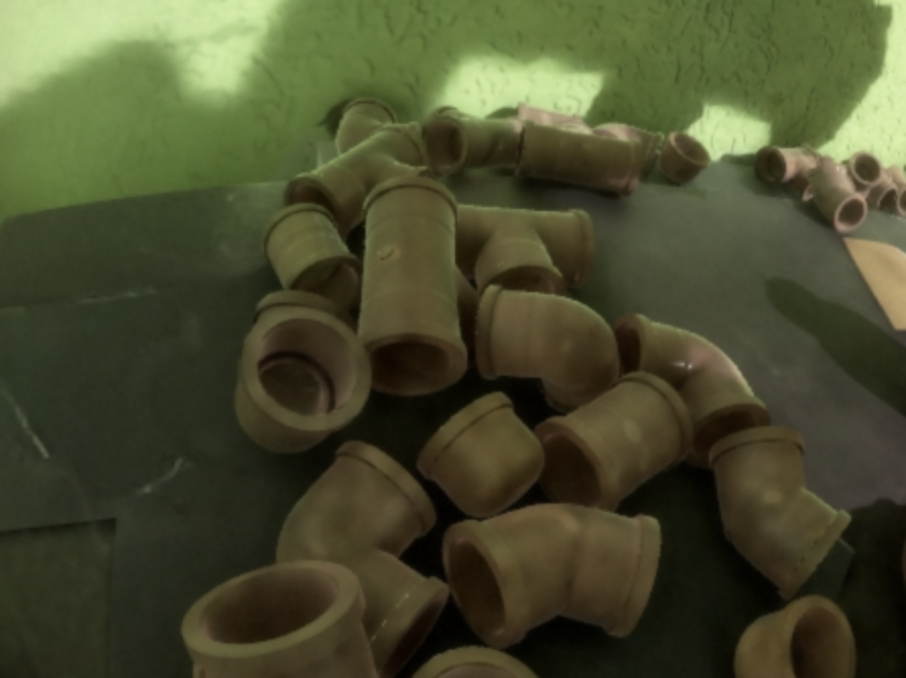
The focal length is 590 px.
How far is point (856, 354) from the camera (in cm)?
28.7
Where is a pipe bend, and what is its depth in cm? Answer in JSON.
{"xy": [598, 567], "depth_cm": 14.6}
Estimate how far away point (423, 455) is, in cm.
17.0
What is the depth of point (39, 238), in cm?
22.8
